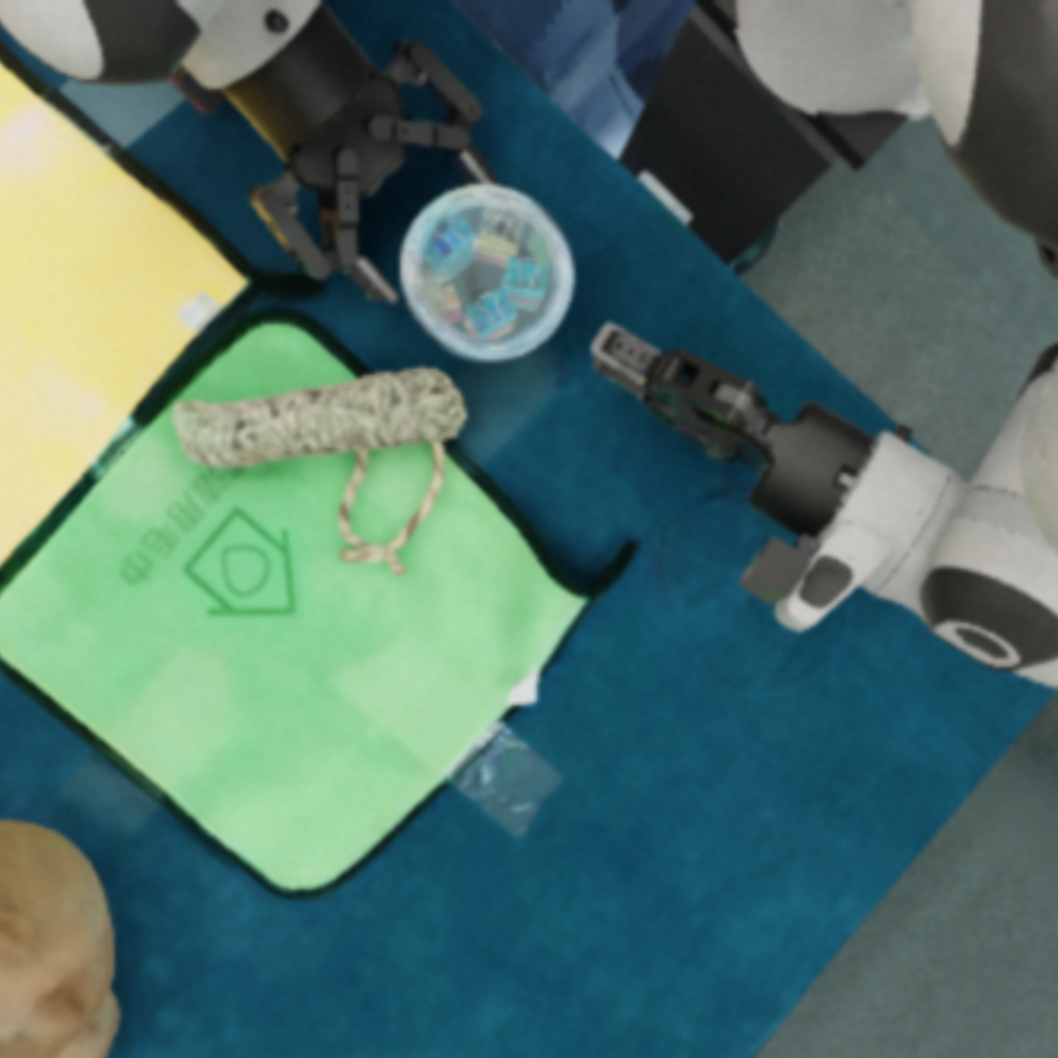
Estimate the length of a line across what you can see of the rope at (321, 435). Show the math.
Real size ≈ 13.5 cm
Edge pixels: (238, 400), (441, 487)
Apparent size = √((441 − 238)² + (487 − 400)²) = 221 px
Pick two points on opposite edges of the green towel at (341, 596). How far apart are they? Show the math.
Real size ≈ 31.8 cm
Edge pixels: (72, 505), (550, 667)
Apparent size = √((550 − 72)² + (667 − 505)²) = 505 px
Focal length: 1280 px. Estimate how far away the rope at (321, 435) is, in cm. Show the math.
Distance from the camera = focal length × real size ÷ apparent size = 1280 × 13.5 ÷ 221 = 78.2 cm
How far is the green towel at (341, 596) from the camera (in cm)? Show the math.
Distance from the camera = focal length × real size ÷ apparent size = 1280 × 31.8 ÷ 505 = 80.6 cm
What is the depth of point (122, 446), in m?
0.807
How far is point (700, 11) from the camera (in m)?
0.874
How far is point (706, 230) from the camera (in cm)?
116.0
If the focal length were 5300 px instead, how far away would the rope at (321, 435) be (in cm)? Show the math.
Distance from the camera = focal length × real size ÷ apparent size = 5300 × 13.5 ÷ 221 = 323.8 cm
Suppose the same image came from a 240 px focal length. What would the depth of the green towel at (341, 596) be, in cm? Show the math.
Distance from the camera = focal length × real size ÷ apparent size = 240 × 31.8 ÷ 505 = 15.1 cm
